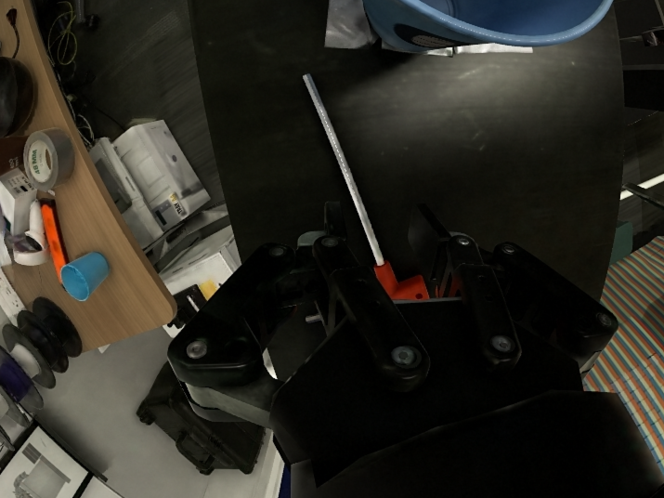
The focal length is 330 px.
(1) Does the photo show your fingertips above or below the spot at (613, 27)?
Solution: below
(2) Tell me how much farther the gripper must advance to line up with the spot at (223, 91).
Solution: approx. 7.6 cm
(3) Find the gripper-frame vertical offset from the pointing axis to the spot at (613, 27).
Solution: up by 14.1 cm
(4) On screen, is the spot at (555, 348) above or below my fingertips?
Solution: below
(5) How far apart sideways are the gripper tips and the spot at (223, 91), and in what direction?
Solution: left by 8.9 cm
